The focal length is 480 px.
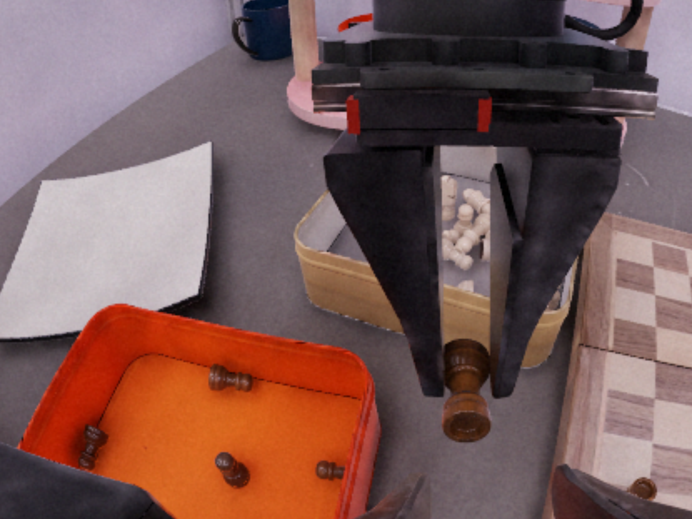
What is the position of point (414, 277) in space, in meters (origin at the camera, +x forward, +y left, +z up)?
(0.117, -0.017, -0.005)

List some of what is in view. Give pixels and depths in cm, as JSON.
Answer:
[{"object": "dark blue cup", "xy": [270, 42], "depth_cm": 65.5}, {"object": "white square plate", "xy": [157, 249], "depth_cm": 38.8}]

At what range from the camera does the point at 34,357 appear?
0.332m

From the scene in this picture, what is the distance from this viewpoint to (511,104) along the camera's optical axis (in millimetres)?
97

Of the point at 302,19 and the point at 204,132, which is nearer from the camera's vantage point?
the point at 302,19

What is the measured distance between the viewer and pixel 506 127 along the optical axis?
0.093 meters

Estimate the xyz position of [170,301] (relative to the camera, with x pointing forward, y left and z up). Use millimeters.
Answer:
(330, 127, -30)

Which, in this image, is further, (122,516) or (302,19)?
(302,19)

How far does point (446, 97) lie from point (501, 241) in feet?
0.162

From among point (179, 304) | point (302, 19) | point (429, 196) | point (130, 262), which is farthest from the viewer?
point (302, 19)

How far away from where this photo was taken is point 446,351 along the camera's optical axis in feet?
0.478

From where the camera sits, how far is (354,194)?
0.352 feet

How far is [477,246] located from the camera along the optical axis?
364 millimetres

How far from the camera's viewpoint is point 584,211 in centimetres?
9.9

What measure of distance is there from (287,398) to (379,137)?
0.227 metres

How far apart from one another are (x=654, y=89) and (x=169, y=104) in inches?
25.14

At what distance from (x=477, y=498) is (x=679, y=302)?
19.6 centimetres

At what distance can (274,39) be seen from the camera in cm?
65.2
